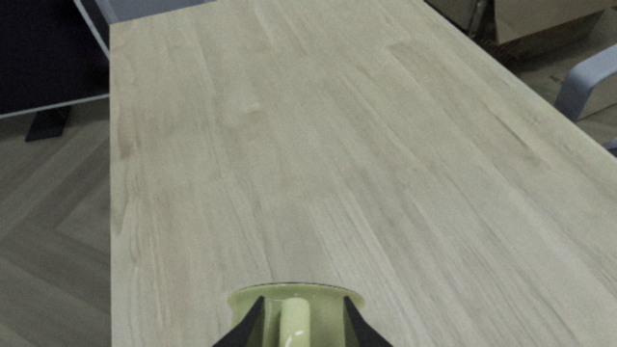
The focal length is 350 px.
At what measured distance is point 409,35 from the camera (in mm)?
531

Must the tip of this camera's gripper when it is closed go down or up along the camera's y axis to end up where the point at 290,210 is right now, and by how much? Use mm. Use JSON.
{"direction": "up", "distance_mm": 35}

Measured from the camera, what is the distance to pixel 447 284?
0.975 ft

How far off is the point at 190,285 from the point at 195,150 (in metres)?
0.16

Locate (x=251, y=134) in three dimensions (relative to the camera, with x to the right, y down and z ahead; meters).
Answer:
(-0.069, -0.047, 0.422)

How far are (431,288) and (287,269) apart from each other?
124 millimetres

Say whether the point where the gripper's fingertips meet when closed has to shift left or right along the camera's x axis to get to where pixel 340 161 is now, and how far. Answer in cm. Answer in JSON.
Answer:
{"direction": "right", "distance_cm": 3.8}

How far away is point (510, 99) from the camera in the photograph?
1.414 ft

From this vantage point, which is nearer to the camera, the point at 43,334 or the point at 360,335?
the point at 360,335

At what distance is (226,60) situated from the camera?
52.0cm

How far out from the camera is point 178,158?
1.328ft

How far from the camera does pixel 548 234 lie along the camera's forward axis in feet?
1.05

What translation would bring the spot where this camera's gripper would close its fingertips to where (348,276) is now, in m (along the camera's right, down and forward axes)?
(0.037, 0.018, 0.117)

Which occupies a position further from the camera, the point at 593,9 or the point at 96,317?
the point at 593,9

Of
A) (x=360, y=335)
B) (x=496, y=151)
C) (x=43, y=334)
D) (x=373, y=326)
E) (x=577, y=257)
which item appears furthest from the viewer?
(x=43, y=334)

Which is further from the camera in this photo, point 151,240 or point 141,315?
point 151,240

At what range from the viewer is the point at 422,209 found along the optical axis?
0.34 m

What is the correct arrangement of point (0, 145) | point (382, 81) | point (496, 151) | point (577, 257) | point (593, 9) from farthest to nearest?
point (0, 145)
point (593, 9)
point (382, 81)
point (496, 151)
point (577, 257)

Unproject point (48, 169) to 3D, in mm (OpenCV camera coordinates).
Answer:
(-1000, -17, 1354)

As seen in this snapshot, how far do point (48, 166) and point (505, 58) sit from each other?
1.92 meters

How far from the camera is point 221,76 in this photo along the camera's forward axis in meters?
0.50

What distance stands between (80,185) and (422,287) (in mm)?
1367

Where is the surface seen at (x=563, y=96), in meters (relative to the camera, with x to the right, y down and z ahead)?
(0.426, -0.128, 0.587)

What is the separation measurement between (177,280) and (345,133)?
0.24 metres

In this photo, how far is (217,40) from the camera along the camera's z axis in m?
0.56

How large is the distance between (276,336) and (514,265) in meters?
0.22

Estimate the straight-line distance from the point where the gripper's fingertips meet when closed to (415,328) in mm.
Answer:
134
